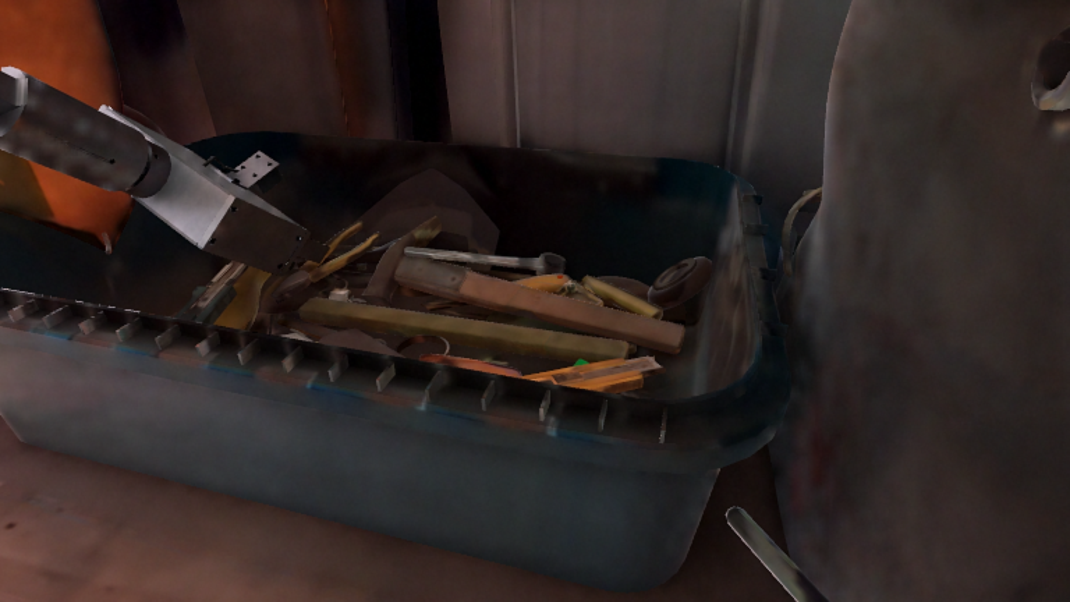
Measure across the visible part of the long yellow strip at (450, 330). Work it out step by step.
True span ≈ 31.4 cm
Endpoints: (299, 309), (628, 356)
Span in pixels = √((628 - 299)² + (356 - 309)²) = 332 px
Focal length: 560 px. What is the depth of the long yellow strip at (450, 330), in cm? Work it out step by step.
Distance = focal length · true span / span in pixels = 560 · 31.4 / 332 = 53.0 cm
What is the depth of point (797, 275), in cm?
42.3
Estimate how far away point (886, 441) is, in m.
0.237
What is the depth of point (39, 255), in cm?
46.8
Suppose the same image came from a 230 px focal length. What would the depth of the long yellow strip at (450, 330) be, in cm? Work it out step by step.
Distance = focal length · true span / span in pixels = 230 · 31.4 / 332 = 21.8 cm
